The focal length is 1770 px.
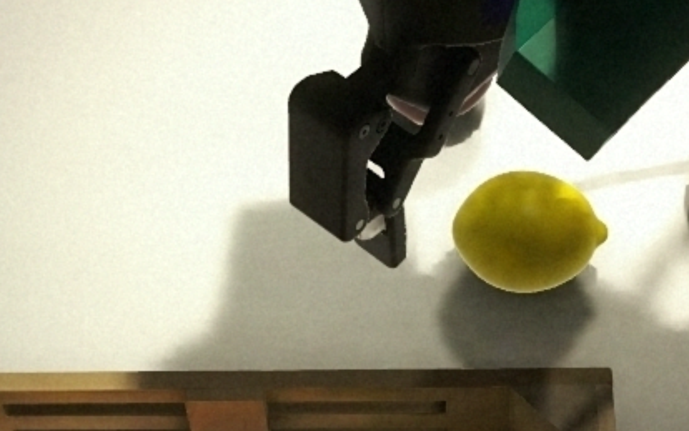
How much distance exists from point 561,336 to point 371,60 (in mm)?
213

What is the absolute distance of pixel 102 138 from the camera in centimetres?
82.7

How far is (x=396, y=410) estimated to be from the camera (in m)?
0.69

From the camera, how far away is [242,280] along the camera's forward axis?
2.540 feet

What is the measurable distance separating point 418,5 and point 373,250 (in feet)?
0.43

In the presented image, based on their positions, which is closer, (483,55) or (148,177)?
(483,55)

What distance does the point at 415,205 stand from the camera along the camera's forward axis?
794 millimetres

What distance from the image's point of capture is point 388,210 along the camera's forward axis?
0.61 meters

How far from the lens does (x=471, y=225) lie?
2.409 ft

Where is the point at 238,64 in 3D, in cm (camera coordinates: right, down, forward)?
(-5.1, -7.3, 85.1)

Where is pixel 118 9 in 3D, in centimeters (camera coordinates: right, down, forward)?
(-11.2, -10.3, 87.8)

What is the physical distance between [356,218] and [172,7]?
0.31 metres

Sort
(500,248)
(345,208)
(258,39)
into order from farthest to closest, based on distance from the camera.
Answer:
(258,39) > (500,248) > (345,208)

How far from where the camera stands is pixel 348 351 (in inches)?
29.48

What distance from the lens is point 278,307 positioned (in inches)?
30.10

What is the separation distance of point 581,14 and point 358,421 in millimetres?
255

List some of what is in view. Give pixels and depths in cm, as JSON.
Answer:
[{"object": "yellow lemon", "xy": [553, 230], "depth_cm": 72.4}]
